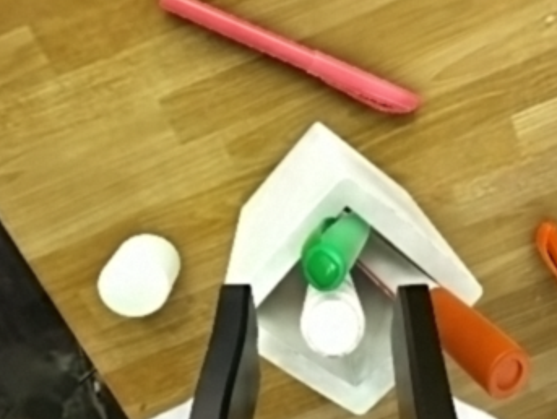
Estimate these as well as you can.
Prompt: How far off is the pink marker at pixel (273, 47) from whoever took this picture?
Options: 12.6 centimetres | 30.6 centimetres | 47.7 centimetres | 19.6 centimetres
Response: 19.6 centimetres

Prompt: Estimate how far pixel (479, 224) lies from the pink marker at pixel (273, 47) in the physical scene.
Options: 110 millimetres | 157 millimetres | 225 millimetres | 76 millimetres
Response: 157 millimetres

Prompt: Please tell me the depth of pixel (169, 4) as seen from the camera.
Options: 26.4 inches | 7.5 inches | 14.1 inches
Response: 7.5 inches

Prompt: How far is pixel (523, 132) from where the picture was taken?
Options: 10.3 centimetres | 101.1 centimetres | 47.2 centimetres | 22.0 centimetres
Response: 22.0 centimetres

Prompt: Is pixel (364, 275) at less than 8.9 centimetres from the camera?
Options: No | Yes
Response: No

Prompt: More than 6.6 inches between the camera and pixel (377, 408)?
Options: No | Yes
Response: Yes

